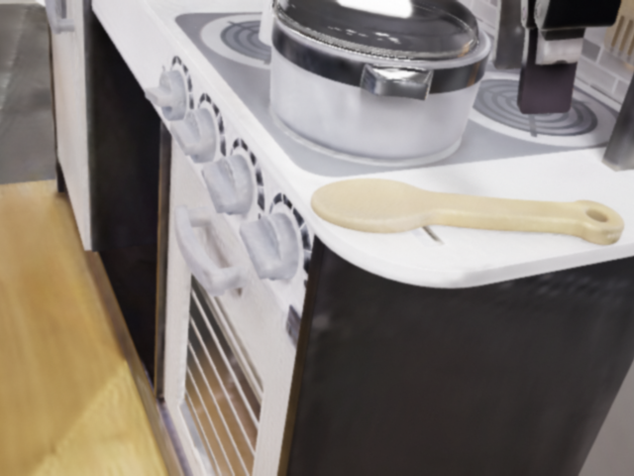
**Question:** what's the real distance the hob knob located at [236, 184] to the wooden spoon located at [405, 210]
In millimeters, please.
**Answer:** 148 millimetres or so.

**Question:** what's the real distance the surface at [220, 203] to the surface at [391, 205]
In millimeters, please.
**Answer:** 147 millimetres or so.

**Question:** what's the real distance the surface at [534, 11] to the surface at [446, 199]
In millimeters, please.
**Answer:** 110 millimetres or so.

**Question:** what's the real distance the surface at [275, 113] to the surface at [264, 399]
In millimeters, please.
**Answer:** 201 millimetres or so.

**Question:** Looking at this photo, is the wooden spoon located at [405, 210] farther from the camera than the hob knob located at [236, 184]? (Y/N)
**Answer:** N

